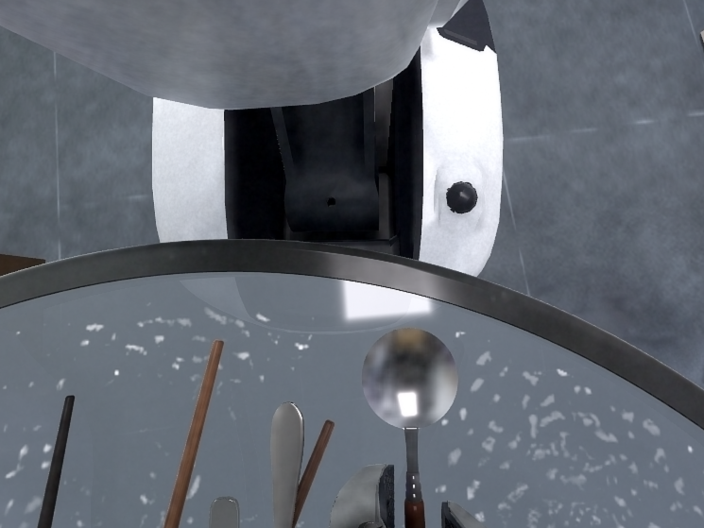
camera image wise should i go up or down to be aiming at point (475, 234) up
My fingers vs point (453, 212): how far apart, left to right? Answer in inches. right: 4.1
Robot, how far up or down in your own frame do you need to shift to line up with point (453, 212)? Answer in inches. up: 9.0
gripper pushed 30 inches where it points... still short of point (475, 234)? no
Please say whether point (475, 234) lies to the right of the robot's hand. yes
